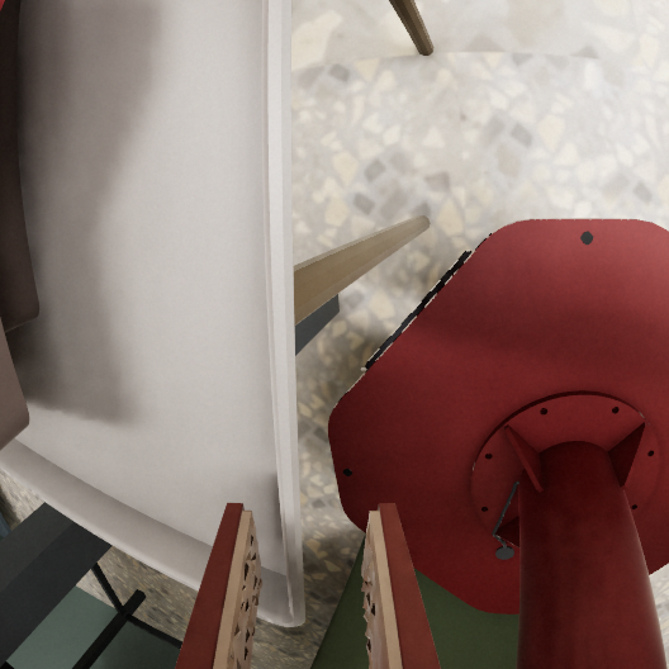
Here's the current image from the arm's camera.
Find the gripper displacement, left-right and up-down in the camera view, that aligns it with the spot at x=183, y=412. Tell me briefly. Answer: 31mm to the left and 22mm up.
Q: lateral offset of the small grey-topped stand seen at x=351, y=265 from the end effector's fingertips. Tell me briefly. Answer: Probably 21mm to the right.
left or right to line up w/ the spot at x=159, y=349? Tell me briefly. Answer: left
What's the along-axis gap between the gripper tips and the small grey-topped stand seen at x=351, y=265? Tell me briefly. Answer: 185mm ahead.
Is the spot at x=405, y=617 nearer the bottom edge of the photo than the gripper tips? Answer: Yes.
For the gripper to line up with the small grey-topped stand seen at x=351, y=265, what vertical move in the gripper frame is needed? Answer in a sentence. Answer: Moving 22mm up aligns it.
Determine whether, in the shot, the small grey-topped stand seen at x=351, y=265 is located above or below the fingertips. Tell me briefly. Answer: In the shot, the small grey-topped stand seen at x=351, y=265 is above the fingertips.
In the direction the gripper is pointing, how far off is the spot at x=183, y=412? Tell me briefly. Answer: 20mm from the fingertips.
